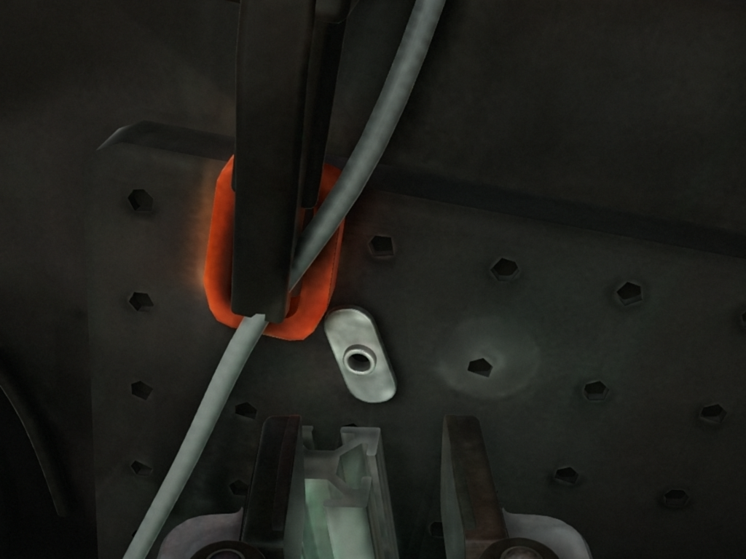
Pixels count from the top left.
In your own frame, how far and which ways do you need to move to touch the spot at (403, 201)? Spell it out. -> Six millimetres to the right, forty-two millimetres up and twenty-six millimetres forward.
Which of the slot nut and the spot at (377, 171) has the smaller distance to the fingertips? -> The slot nut.
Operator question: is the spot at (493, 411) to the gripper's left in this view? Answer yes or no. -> No.
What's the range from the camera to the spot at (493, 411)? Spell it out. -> One hundred ninety-eight millimetres.
